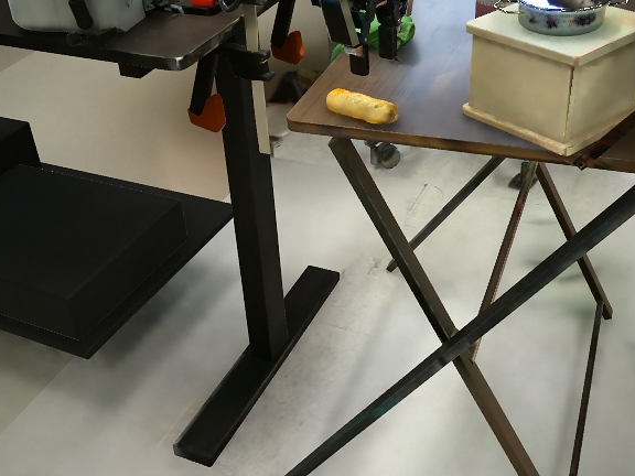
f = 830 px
Estimate depth: the surface at (329,376). (in cm) -> 163.9 centimeters.
What distance is the yellow bread roll at (381,111) from the camera at (cm)? -> 96.2 centimeters.
Could you estimate how far the metal pot at (534,24) is from the camera (cm)? -> 88.0 centimeters.
State how much farther from the camera the surface at (131,208) is than the surface at (228,49). (in cm) -> 54.3 centimeters.
When you look at this picture and think about how far things are from the camera, which would you say is nearer, the surface at (241,64) or the surface at (230,328)? -> The surface at (241,64).
Which one is farther, camera-wise: the surface at (609,307) or the surface at (550,126)? -> The surface at (609,307).
